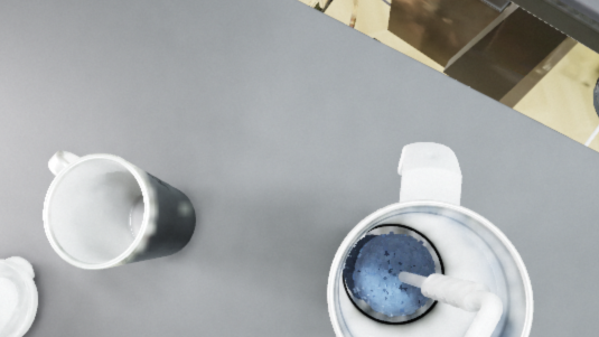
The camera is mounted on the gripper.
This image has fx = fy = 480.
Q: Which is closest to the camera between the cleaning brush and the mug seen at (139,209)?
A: The cleaning brush
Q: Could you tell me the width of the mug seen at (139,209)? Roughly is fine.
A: 8 cm
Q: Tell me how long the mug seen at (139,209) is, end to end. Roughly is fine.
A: 13 cm
